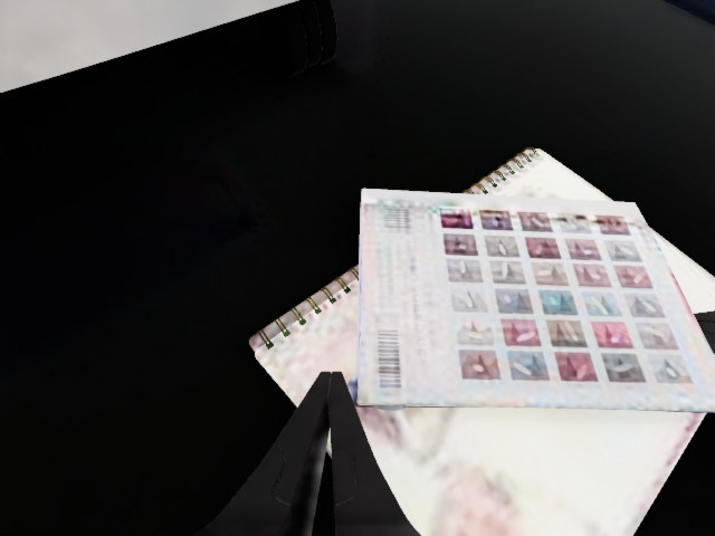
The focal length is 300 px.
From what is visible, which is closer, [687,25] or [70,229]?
[70,229]

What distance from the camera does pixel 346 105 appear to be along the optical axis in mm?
216

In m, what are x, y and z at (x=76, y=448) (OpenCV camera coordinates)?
(-0.112, 0.072, 0.118)

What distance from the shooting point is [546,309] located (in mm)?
127

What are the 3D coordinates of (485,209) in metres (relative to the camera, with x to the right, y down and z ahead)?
(0.064, -0.029, 0.148)

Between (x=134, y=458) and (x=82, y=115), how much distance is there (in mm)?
216

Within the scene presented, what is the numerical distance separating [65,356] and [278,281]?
98mm

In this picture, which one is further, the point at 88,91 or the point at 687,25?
the point at 687,25

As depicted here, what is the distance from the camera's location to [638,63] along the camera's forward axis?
0.261m

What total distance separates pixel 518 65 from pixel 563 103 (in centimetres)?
5.3

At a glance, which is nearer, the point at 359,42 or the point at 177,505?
the point at 177,505

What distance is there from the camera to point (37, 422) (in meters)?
0.121

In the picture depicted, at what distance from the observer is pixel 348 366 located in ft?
0.424

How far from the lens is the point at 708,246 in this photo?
178 mm

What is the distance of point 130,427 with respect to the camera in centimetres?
12.2

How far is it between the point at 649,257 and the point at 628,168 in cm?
10.1

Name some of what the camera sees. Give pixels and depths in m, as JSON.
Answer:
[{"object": "flat rectangular box", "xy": [597, 292], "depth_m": 0.132}]

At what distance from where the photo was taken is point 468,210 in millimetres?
147
